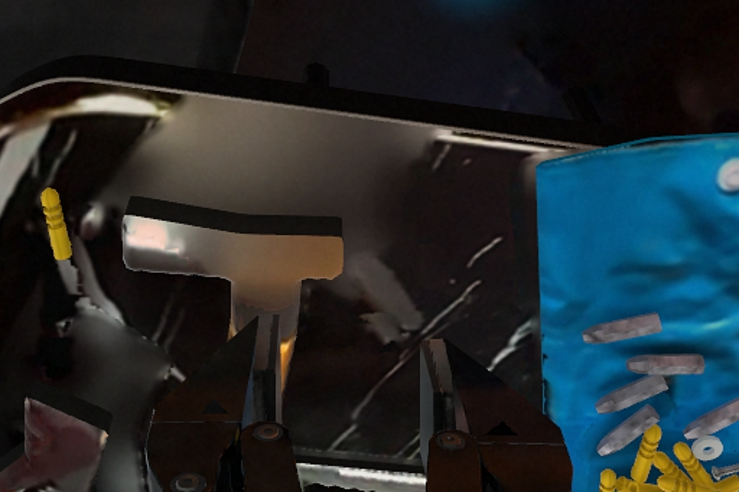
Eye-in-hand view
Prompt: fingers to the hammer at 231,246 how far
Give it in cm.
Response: 8.3 centimeters

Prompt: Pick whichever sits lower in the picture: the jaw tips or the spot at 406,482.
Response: the spot at 406,482

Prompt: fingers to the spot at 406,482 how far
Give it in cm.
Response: 14.8 centimeters

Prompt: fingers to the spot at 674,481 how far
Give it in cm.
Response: 17.2 centimeters

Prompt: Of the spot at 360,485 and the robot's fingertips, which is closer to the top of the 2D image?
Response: the robot's fingertips

